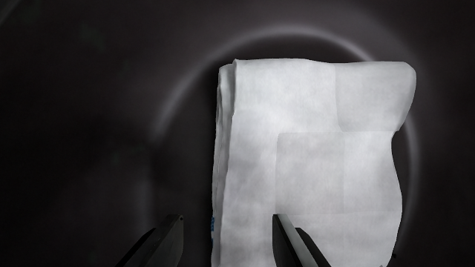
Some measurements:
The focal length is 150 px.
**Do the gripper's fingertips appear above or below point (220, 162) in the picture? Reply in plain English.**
In the picture, the gripper's fingertips are below point (220, 162).

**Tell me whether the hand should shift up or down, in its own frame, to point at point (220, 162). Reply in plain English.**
Shift up.

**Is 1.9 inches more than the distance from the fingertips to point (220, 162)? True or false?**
true

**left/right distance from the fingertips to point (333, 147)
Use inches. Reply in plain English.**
2.5 inches to the right or so.

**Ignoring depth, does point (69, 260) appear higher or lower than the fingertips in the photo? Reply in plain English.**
In the photo, point (69, 260) appears lower than the fingertips.

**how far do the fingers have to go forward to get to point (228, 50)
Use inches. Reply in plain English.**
Roughly 0.9 inches.

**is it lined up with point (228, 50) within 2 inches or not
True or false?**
false

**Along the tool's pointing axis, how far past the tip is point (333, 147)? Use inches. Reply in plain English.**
About 0.3 inches, forward only.

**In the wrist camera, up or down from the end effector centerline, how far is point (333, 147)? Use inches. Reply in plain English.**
Offset is 1.7 inches up.

